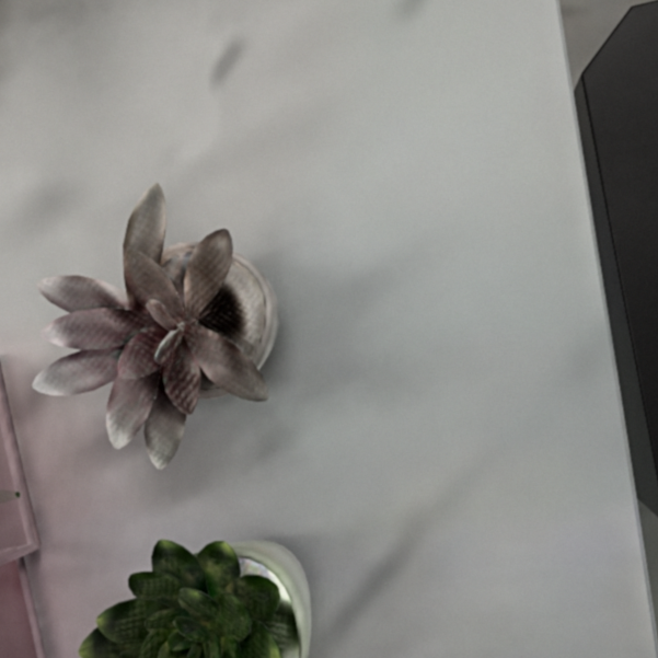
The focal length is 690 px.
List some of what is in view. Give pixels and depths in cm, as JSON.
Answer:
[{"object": "pinkish leaf plant", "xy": [217, 347], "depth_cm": 23.6}, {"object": "green succulent", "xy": [164, 647], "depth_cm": 23.7}]

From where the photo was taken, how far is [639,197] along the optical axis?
2.440 feet

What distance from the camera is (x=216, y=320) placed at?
0.267 metres

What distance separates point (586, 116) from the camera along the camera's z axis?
2.519 ft

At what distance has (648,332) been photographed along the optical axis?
2.429 ft

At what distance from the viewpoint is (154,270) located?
241mm

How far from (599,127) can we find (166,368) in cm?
65.6

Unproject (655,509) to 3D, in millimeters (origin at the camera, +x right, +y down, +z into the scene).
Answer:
(346, 191, 772)

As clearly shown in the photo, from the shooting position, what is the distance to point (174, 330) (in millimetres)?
232

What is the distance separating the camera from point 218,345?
0.237 meters

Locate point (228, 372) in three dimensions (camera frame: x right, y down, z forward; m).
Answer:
(-0.035, 0.015, 0.234)

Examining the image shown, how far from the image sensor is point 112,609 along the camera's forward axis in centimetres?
23.4
